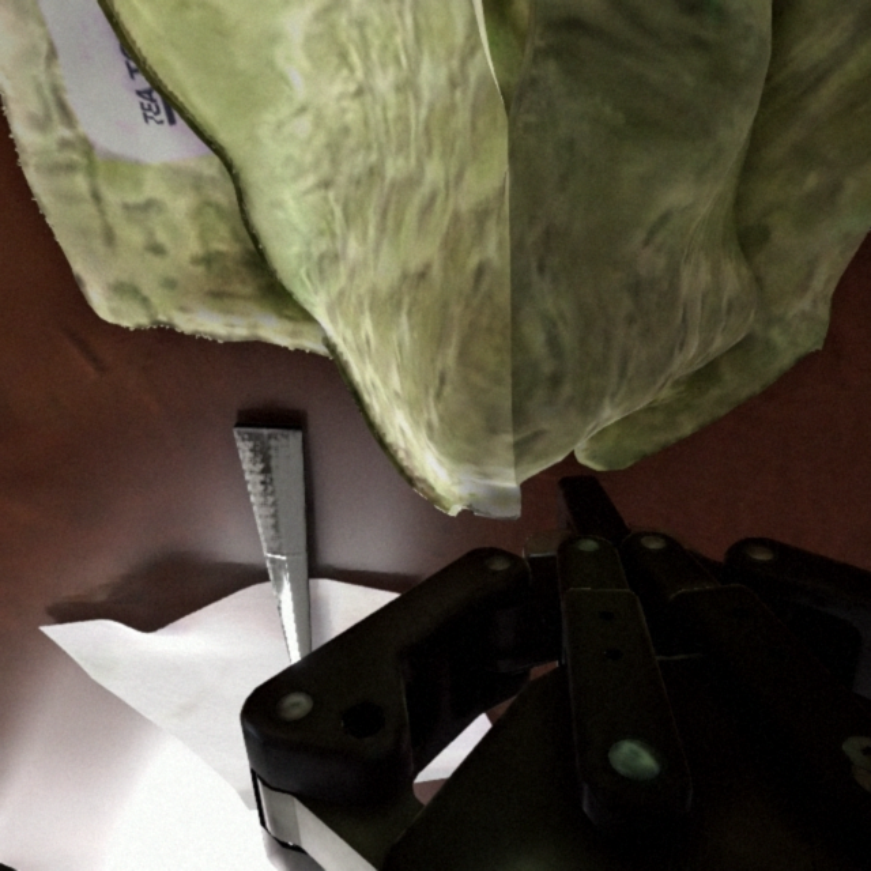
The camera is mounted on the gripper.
How much does the wrist need to advance for the fingertips to be even with the metal fork, in inches? Digits only.
0.2
To center the metal fork on the gripper's axis, what sideways and vertical motion is required, in inches? Digits only. Positive means right and up.
[-3.2, 0.0]
If the end effector travels 8.1 in straight along where it's pointed, does it stop short of the spot at pixel 37,817?
No
Horizontal alignment with the spot at pixel 261,851 requires moving which way, left or right?
left
What planar nudge makes the fingers point straight at the spot at pixel 796,530, in inches? Digits only. Use signs: + is right and up.
[2.8, -0.6]
